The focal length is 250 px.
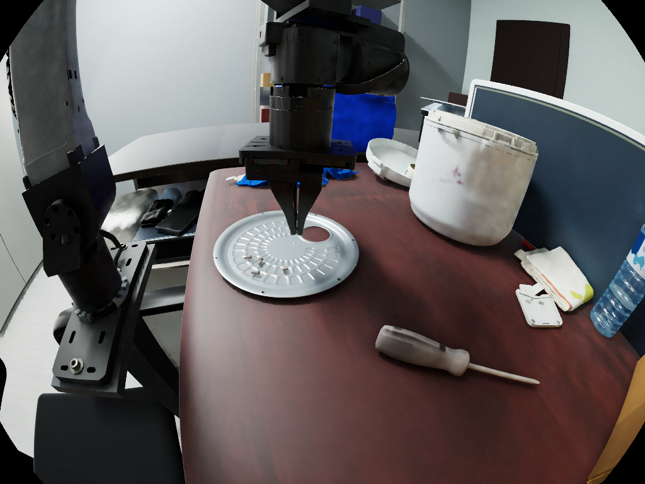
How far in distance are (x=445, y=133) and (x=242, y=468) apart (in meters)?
0.432

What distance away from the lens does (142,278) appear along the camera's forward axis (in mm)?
236

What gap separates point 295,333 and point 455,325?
0.555 ft

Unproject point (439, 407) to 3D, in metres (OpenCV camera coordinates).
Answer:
(0.096, 0.137, 0.164)

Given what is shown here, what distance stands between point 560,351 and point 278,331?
1.106 ft

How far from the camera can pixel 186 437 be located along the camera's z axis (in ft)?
0.430

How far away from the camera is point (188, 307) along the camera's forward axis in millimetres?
239

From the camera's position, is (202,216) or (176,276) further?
(176,276)

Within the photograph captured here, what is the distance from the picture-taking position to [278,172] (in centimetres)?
20.8

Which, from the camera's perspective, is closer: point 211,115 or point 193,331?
point 193,331

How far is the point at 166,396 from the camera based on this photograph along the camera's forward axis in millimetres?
290

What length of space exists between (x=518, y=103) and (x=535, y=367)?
0.496 meters

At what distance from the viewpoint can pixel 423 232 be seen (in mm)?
398

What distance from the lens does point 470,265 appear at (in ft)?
1.085

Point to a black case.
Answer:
(173, 222)

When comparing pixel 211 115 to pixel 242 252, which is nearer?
pixel 242 252

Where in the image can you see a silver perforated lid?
[266, 234]

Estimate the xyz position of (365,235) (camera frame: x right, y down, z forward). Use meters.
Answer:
(0.064, -0.010, 0.375)

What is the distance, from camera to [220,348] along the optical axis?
20.1 centimetres

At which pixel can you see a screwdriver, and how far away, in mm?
(403,343), 193 mm

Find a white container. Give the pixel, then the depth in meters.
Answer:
(467, 201), 0.324 meters

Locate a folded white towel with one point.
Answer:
[569,295]

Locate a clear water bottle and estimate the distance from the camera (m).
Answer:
[597,315], 0.212 m
